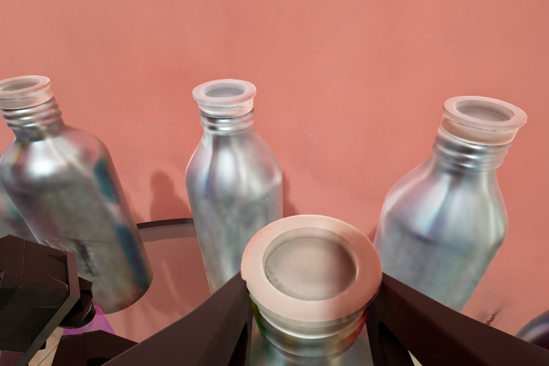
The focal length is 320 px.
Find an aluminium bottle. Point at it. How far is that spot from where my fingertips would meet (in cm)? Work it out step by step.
Where the fingertips would meet: pixel (308, 287), depth ≈ 9.4 cm
Aluminium bottle: pixel (57, 202), depth ≈ 22.8 cm
Forward = object depth − fingertip depth = 22.8 − 9.4 = 13.4 cm
Right of the fingertips ≈ -16.6 cm
Down from the fingertips ≈ -2.5 cm
Straight-line distance = √(forward² + right² + down²) = √(13.4² + (-16.6)² + (-2.5)²) = 21.5 cm
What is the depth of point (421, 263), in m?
0.175
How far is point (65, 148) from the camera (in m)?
0.227
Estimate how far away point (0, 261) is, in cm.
9.3
